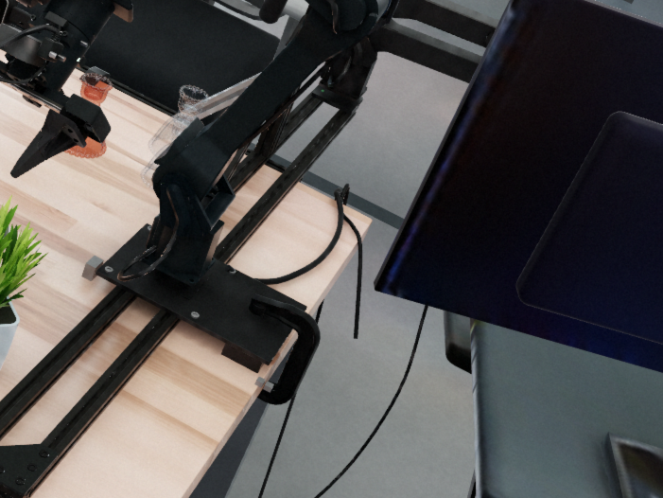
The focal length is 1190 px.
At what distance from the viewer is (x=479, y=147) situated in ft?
2.90

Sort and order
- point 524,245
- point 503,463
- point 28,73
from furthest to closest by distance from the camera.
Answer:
point 28,73
point 503,463
point 524,245

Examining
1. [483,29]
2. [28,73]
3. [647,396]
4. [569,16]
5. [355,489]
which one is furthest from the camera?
[355,489]

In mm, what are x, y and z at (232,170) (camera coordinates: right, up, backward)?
(-120, 94, -1439)

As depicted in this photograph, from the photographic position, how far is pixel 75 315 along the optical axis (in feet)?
4.01

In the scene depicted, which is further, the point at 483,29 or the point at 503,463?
the point at 483,29

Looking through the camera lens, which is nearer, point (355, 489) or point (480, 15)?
point (480, 15)

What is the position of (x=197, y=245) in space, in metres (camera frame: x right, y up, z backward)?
(-0.141, 0.003, -1.254)

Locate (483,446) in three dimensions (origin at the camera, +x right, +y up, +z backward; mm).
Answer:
(132, -171, -1046)

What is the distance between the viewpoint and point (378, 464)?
2500 millimetres

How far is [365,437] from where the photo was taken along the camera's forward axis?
2554 mm

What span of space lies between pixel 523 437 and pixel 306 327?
0.30 m

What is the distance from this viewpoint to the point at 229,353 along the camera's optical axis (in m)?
1.26

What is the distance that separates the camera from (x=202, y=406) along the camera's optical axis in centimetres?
118.3

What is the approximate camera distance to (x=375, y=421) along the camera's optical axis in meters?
2.61

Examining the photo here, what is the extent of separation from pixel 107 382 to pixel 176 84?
49.41 inches

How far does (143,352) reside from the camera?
1184mm

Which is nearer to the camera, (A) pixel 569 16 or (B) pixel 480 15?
(A) pixel 569 16

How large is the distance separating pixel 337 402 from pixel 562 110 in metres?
1.80

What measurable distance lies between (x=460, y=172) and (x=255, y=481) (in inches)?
60.42

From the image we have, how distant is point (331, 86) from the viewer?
1765 mm

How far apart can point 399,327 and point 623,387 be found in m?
1.74

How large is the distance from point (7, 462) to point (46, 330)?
0.702ft
